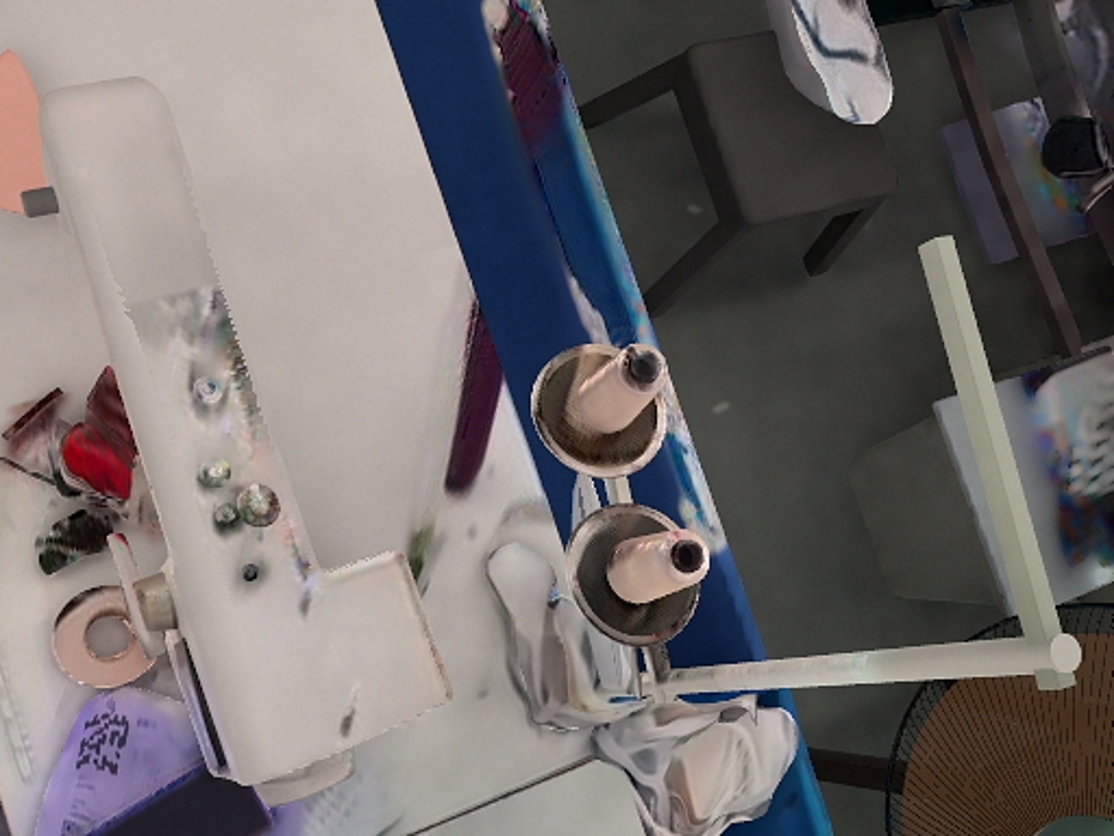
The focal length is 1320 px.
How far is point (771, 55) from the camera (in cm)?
204.4
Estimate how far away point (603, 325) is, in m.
1.435
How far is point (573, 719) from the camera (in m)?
1.232
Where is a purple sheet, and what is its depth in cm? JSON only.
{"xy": [129, 756], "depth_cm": 109.3}
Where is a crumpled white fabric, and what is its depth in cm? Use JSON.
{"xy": [529, 575], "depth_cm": 123.4}
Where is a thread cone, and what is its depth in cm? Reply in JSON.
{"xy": [666, 560], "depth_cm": 96.8}
